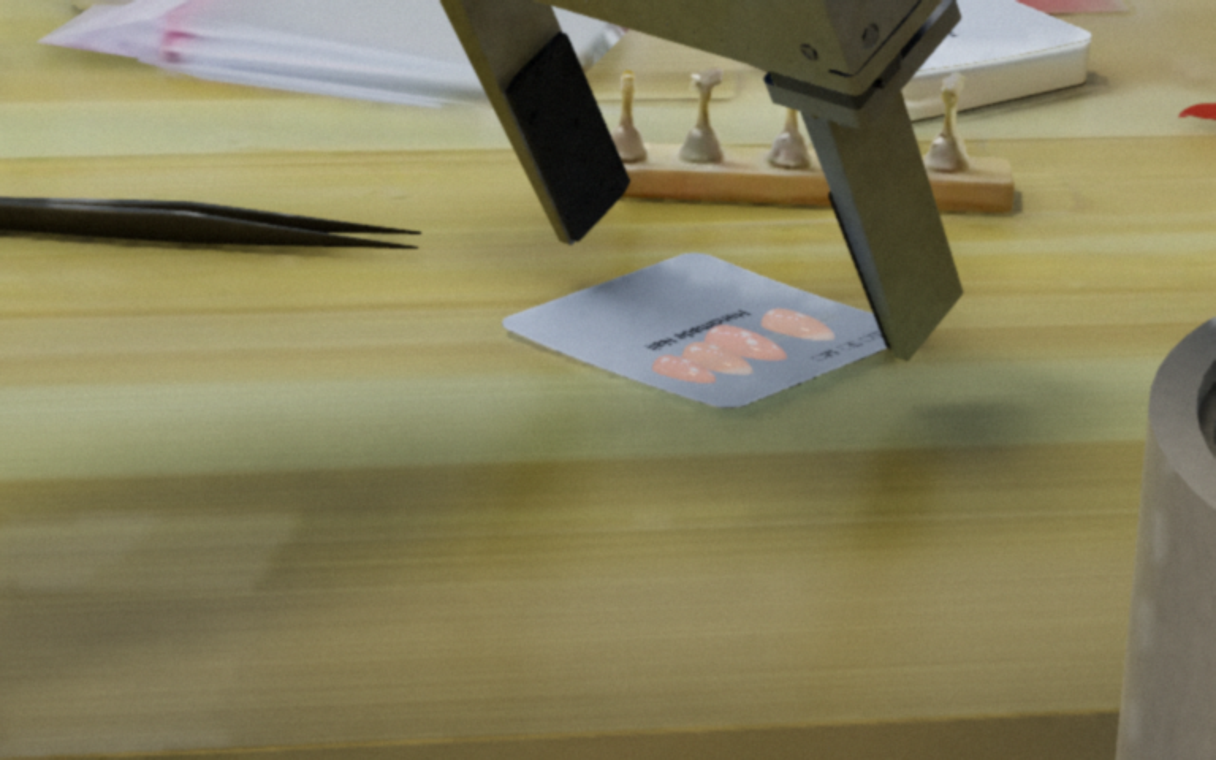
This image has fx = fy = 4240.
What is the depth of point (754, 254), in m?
1.06
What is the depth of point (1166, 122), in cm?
117.5
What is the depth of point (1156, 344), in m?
1.02
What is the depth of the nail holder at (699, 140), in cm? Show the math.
True span ≈ 2.5 cm
Edges: (702, 68), (702, 166)
Span in pixels = 166 − 68 = 98 px
Depth = focal length × true span ÷ span in pixels = 4240 × 2.5 ÷ 98 = 108.2 cm
